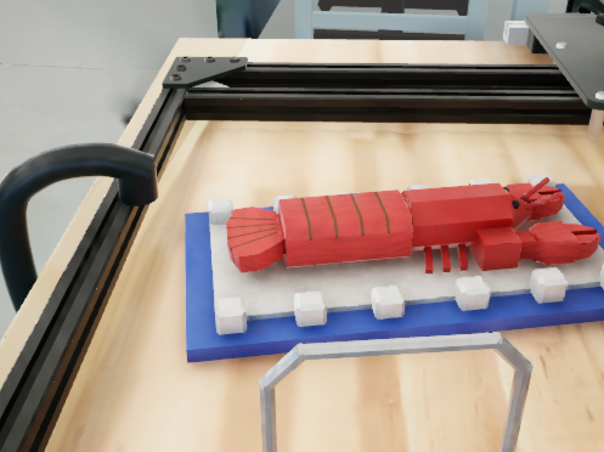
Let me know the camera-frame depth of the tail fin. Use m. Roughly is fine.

Roughly 0.37 m.

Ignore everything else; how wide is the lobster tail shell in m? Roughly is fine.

Roughly 0.04 m.

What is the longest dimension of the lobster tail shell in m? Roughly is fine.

Roughly 0.06 m.

